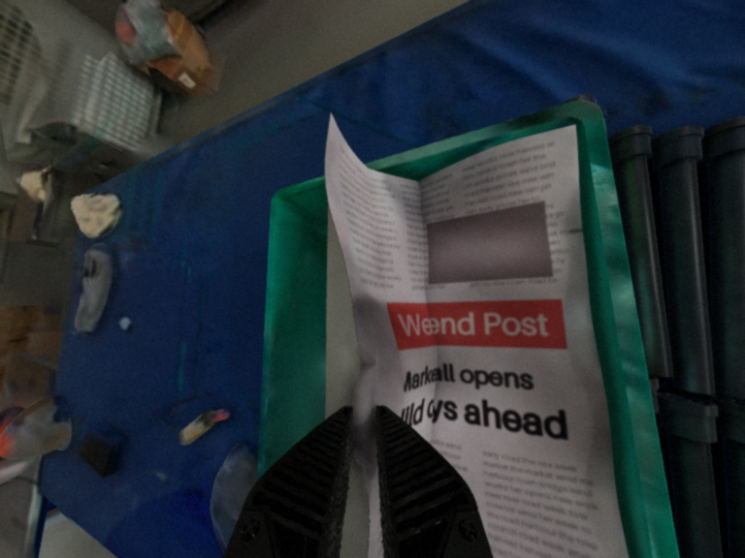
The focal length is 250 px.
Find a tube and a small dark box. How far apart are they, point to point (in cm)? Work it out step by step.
Tube: at (683, 232), depth ≈ 23.2 cm
Small dark box: at (99, 448), depth ≈ 61.6 cm
Gap across the image ≈ 108.4 cm
Depth gap = 61.6 - 23.2 = 38.4 cm
Straight-line distance = sqrt(gap across the image^2 + depth gap^2) = sqrt(108.4^2 + 38.4^2) = 115.0 cm
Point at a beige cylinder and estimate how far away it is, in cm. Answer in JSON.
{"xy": [194, 433], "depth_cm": 47.7}
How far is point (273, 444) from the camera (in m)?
0.254
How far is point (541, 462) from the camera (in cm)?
16.4
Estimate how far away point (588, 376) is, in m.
0.160
